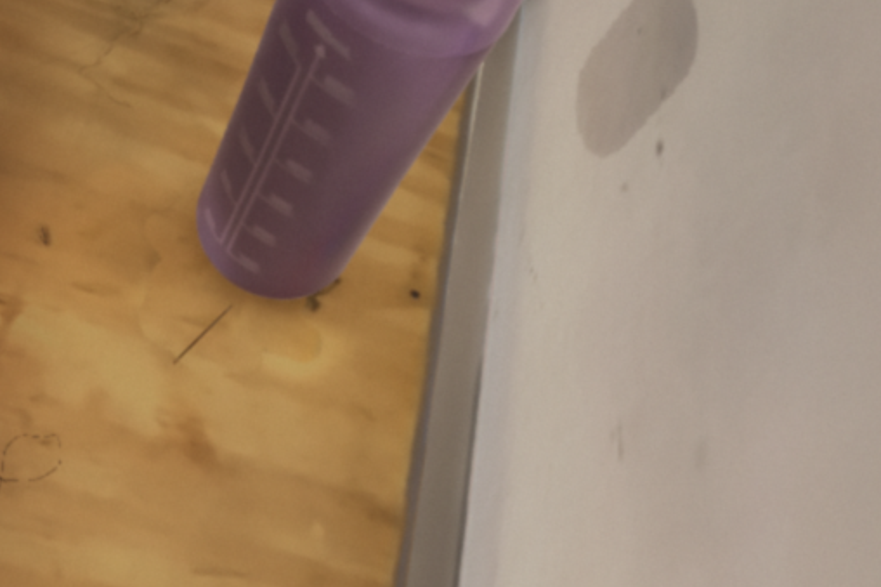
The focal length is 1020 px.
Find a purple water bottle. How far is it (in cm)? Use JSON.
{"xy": [351, 91], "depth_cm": 31.1}
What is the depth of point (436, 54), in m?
0.294
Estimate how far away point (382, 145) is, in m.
0.333
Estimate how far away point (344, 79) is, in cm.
30.8
